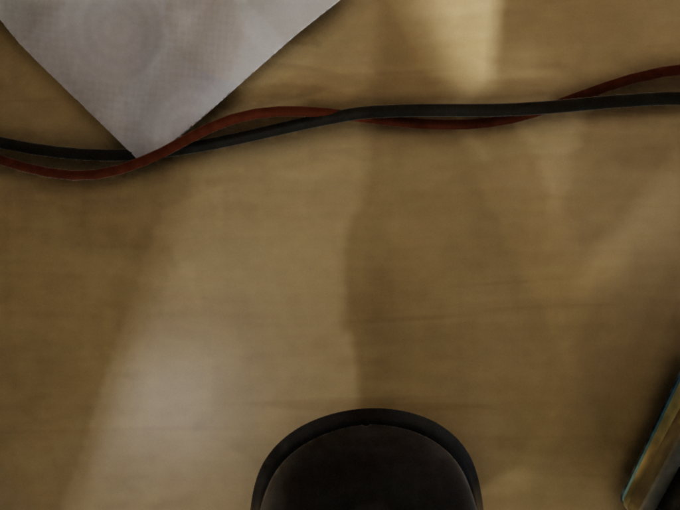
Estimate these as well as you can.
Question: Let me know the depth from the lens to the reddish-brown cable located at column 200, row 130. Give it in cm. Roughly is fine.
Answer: 18 centimetres.

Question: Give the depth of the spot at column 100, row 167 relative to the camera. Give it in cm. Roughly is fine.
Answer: 20 centimetres.

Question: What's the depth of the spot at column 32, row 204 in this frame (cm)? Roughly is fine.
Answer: 20 centimetres.

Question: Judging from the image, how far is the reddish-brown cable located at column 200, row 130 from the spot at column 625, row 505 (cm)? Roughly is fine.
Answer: 20 centimetres.

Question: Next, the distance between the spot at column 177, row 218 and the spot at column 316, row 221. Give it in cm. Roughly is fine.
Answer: 5 centimetres.

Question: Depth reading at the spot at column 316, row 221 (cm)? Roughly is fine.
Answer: 19 centimetres.

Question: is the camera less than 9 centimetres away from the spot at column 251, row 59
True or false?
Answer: False.

